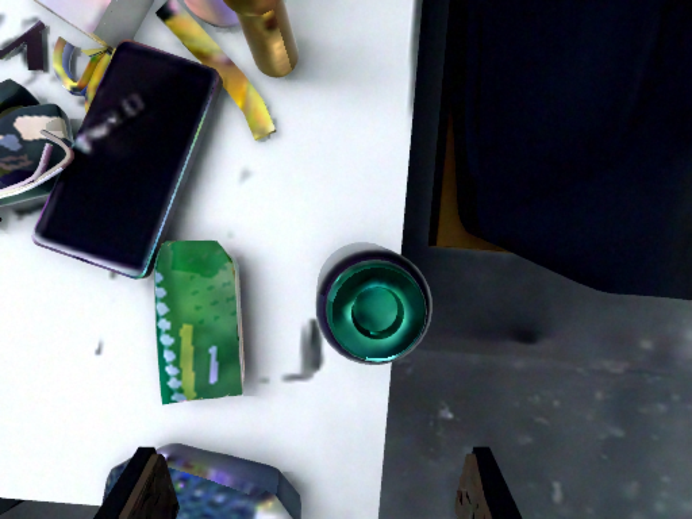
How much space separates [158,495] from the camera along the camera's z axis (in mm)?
91

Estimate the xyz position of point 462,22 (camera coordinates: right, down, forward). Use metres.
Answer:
(0.237, -0.482, 0.726)

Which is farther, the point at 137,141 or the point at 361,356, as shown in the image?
the point at 137,141

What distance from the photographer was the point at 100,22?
236 mm

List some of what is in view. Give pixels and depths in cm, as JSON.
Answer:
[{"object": "dark green-topped cylinder", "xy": [371, 326], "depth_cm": 16.5}, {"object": "dark clip", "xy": [34, 41], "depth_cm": 26.0}, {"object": "green packet", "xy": [214, 353], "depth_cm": 23.6}, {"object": "black phone", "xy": [156, 139], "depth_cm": 24.6}, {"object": "golden brown cylinder", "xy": [272, 42], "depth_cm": 22.4}]

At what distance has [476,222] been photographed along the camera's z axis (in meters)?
0.727

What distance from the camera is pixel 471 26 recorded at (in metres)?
0.668

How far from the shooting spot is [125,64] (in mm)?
248

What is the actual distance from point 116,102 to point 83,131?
3.0 cm

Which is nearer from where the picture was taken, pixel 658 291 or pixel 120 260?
pixel 120 260

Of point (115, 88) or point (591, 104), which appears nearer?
point (115, 88)

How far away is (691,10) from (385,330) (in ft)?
2.718

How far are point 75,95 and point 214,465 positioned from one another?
281 millimetres

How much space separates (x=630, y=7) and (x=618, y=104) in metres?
0.142

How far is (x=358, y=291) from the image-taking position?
15.5cm

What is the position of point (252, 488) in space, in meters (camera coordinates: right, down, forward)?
(-0.062, 0.152, 0.237)

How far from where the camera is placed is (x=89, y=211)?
0.241 m

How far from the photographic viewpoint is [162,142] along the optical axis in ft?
0.807
